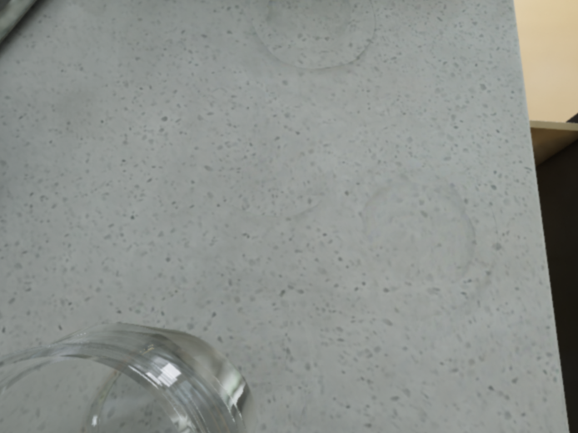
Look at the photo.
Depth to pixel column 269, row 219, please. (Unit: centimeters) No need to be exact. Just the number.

29

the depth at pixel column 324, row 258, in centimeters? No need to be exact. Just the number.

28

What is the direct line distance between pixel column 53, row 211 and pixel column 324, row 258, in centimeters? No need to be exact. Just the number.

18

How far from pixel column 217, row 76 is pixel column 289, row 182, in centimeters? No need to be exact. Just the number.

10

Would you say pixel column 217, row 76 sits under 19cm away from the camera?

No

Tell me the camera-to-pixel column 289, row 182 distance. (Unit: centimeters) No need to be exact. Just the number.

30

